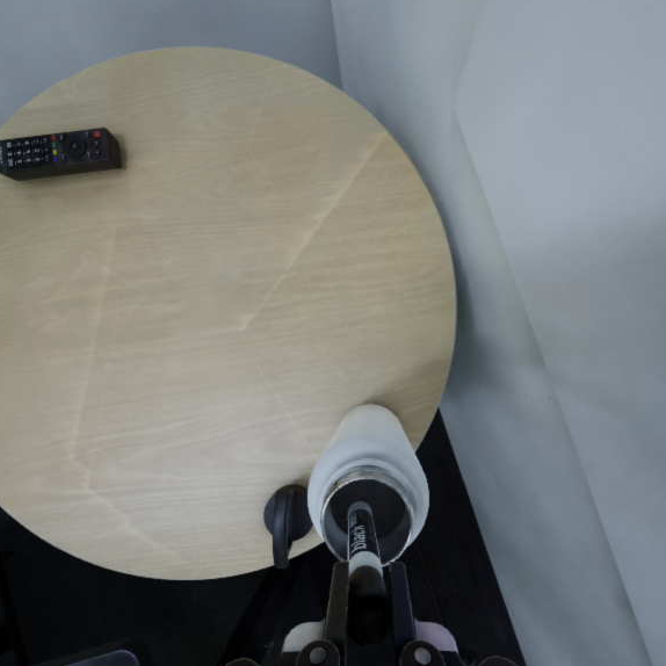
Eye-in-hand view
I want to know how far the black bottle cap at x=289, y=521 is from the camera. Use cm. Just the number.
36.5
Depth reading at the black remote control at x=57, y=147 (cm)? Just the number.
48.5
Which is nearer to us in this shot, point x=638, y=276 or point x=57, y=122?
point x=638, y=276
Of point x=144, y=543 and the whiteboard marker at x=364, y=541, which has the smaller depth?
whiteboard marker at x=364, y=541
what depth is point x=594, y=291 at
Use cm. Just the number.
18.3
